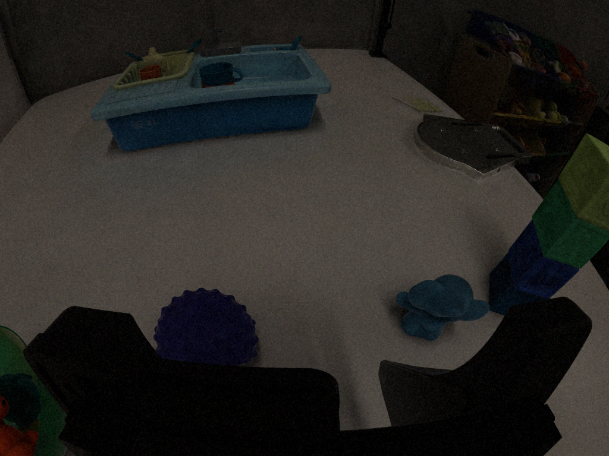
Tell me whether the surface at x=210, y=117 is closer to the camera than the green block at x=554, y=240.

No.

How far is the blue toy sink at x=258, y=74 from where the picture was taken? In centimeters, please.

Around 56.5 cm.

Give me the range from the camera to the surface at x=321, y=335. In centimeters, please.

Around 27.4 cm.

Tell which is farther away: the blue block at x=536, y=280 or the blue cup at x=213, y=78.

The blue cup.

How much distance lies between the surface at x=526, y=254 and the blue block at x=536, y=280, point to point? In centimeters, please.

Around 2.8 cm.

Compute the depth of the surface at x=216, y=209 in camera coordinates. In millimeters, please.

Around 374 mm.

